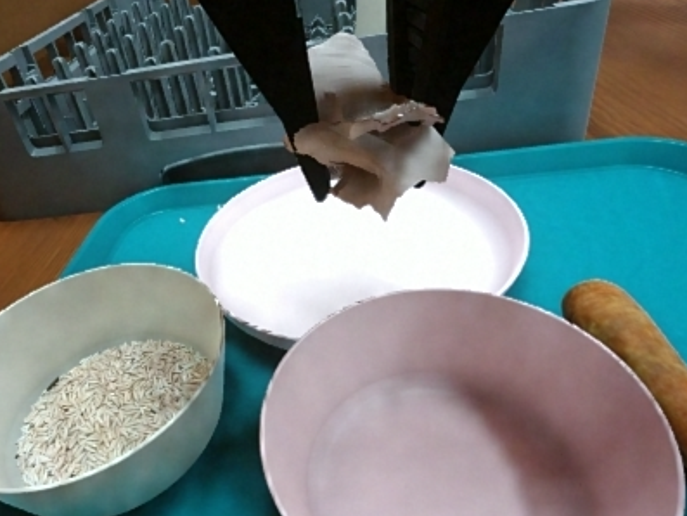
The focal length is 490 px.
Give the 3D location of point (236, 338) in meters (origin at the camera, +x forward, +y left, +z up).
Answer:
(0.256, 0.058, -0.043)

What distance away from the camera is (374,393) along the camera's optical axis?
0.216 m

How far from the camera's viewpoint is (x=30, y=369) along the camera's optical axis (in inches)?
8.67

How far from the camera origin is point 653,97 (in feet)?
1.519

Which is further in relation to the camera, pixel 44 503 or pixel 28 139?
pixel 28 139

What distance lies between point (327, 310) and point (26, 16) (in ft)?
1.722

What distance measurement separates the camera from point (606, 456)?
0.564 feet

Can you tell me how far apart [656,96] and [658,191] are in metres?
0.174

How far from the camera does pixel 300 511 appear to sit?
15.6cm

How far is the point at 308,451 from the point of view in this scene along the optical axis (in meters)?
0.188

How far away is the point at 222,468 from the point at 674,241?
266mm

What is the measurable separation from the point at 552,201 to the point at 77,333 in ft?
0.970

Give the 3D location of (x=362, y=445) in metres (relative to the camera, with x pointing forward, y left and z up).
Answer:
(0.199, -0.007, -0.076)

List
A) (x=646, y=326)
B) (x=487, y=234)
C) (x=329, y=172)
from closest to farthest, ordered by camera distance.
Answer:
(x=329, y=172) → (x=646, y=326) → (x=487, y=234)

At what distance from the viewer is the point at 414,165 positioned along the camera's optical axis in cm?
12.1

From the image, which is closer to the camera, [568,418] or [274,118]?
[568,418]

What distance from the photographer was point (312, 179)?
14.0 cm
